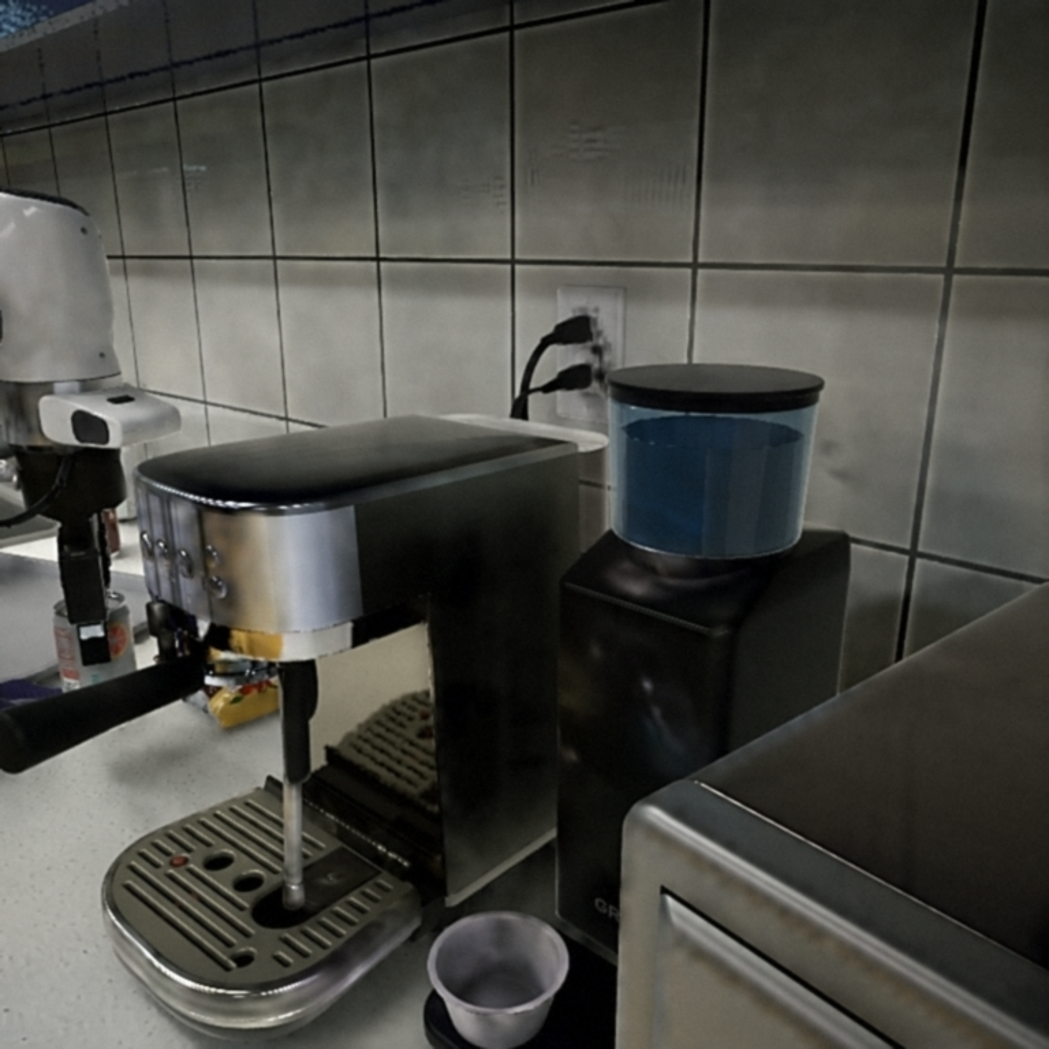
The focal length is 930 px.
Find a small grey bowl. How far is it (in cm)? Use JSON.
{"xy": [511, 984], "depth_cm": 52.8}
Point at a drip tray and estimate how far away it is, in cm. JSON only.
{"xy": [247, 1000], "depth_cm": 48.4}
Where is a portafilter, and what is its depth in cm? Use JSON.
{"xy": [30, 732], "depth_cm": 43.2}
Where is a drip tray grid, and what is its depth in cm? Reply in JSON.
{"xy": [159, 930], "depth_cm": 52.7}
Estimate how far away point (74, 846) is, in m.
0.677
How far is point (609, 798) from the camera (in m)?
0.541
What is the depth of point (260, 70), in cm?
108.6
